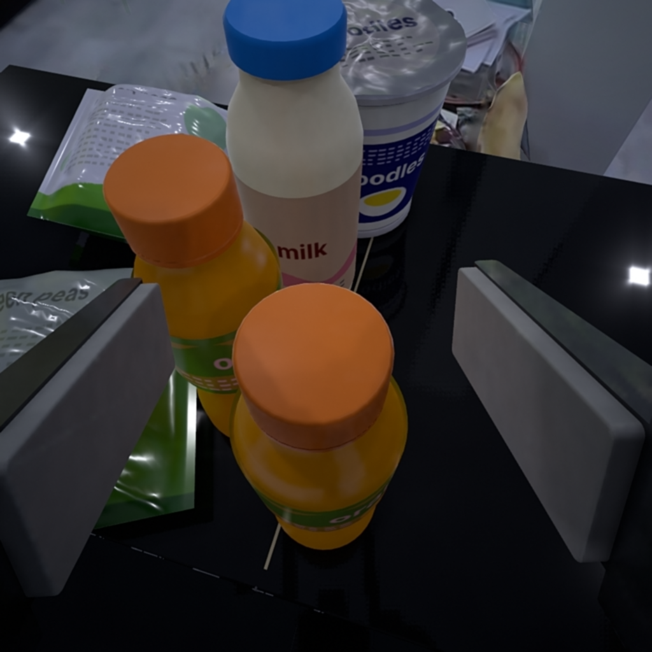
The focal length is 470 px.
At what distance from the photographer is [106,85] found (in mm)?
397

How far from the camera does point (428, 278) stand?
294mm

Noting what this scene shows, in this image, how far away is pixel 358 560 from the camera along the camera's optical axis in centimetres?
21.6

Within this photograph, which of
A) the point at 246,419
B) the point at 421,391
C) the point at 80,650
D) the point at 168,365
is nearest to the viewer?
the point at 168,365

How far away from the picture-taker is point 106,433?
61 mm

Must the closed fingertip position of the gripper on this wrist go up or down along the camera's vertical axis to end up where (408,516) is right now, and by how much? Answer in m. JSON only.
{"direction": "down", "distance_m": 0.092}

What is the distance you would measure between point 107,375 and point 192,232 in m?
0.060

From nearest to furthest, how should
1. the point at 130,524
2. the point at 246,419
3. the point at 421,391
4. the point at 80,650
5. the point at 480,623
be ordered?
1. the point at 246,419
2. the point at 480,623
3. the point at 130,524
4. the point at 421,391
5. the point at 80,650

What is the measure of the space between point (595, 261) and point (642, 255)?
3.1 cm

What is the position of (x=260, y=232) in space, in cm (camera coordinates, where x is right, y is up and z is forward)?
(-2.3, 3.2, 16.3)

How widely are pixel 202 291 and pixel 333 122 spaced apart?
8.8 cm

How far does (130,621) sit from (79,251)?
465mm

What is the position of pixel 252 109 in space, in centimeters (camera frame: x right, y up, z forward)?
(-2.7, 7.9, 17.4)

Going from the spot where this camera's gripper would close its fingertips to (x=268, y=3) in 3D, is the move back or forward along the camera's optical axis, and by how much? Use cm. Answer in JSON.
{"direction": "forward", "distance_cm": 7.0}

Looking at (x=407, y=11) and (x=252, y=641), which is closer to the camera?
(x=407, y=11)

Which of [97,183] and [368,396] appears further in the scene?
[97,183]

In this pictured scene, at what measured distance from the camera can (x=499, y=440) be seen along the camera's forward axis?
243mm

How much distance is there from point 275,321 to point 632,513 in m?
0.067

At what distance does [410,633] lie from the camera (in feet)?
0.663

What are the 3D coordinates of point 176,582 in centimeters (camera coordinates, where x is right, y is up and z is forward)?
(-18.0, -30.8, 57.0)

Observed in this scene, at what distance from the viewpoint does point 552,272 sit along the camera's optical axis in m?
0.295

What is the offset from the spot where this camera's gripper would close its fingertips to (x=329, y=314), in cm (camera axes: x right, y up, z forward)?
(0.3, 0.1, 0.7)

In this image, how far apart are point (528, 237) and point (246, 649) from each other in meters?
0.528

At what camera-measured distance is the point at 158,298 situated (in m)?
0.084

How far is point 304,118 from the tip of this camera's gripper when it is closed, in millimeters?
111

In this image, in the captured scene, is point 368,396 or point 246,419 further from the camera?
point 246,419

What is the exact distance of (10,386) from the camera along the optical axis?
0.052m
